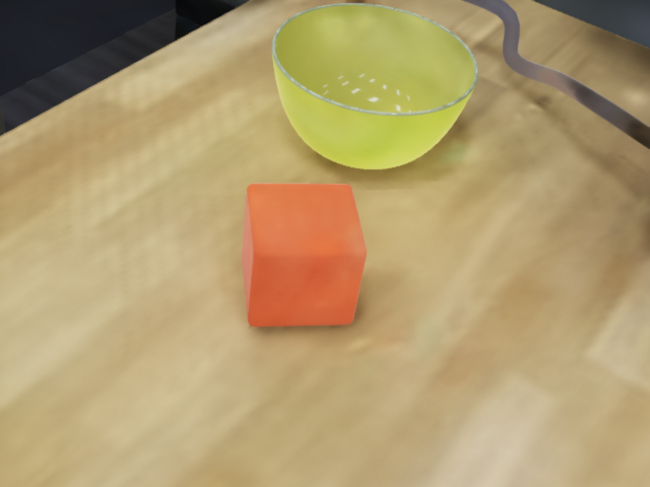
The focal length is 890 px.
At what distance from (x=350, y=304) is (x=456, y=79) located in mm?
184

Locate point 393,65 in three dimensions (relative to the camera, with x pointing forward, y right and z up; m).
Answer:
(0.569, 0.044, 0.114)

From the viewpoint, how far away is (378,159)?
502mm

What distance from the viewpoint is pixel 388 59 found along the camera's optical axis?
0.569 meters

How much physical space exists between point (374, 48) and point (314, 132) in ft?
0.334

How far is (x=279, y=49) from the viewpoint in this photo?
52.2 cm

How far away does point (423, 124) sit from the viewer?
0.481 metres

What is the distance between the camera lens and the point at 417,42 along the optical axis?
0.558 meters

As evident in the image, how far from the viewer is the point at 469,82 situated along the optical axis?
0.516 meters

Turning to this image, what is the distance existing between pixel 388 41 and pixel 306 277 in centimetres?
21.9

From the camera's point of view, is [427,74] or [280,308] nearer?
[280,308]

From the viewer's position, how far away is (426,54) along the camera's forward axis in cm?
55.7

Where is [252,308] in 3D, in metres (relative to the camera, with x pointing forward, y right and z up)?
(0.418, -0.034, -0.031)

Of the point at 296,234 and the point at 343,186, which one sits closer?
the point at 296,234

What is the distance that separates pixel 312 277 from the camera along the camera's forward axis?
408 mm

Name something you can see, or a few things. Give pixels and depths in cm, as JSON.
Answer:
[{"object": "orange block", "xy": [297, 265], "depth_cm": 40.1}, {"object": "yellow bowl", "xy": [337, 73], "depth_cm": 56.9}]

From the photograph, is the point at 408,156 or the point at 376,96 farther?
the point at 376,96

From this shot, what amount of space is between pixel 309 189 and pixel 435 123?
0.319 feet
